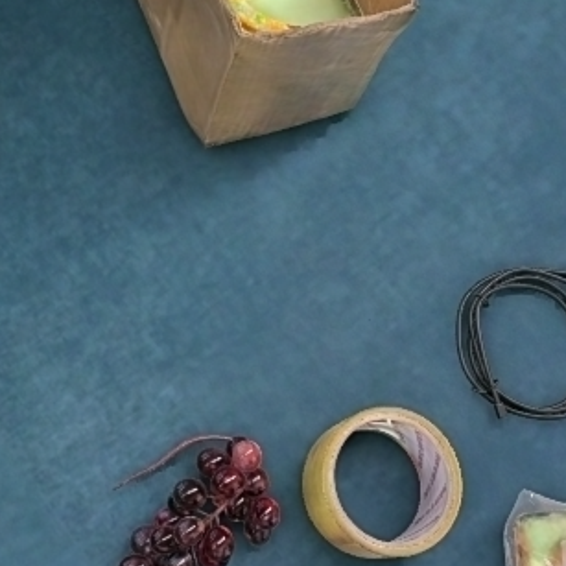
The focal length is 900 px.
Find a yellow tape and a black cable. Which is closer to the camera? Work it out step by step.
Yellow tape: at (447, 491), depth ≈ 57.5 cm
Black cable: at (478, 303), depth ≈ 66.2 cm
Depths: 57.5 < 66.2
Closer: yellow tape
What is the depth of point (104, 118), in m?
0.678
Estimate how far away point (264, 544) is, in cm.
59.0
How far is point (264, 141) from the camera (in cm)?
69.4
